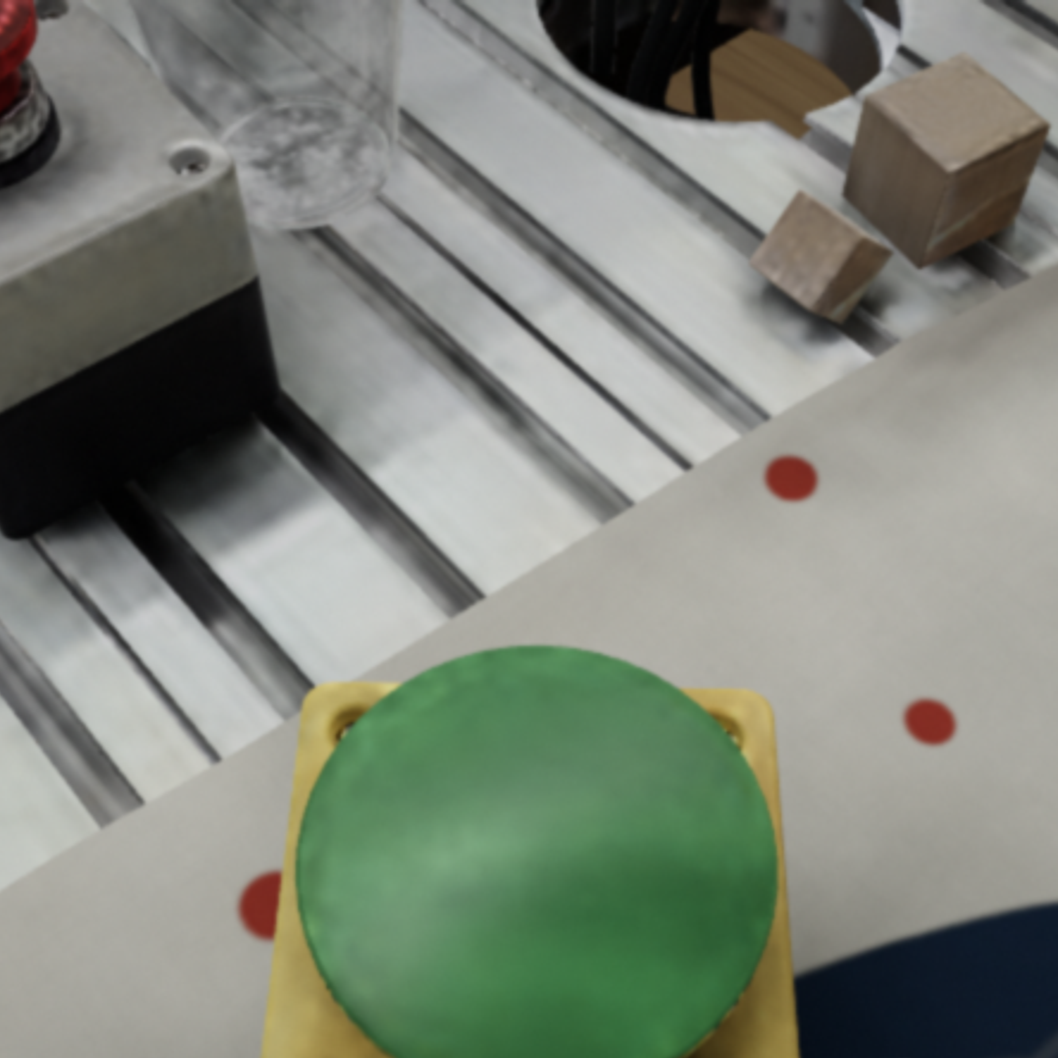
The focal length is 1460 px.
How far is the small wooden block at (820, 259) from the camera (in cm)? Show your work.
True size ≈ 2.7 cm
Opposite edges: (774, 225), (864, 291)
Apparent size = √((864 − 774)² + (291 − 225)²) = 112 px
Distance from the camera = focal length × true size / apparent size = 1460 × 2.7 / 112 = 35.2 cm
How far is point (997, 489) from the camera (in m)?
0.32
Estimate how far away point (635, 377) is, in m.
0.34
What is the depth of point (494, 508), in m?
0.32
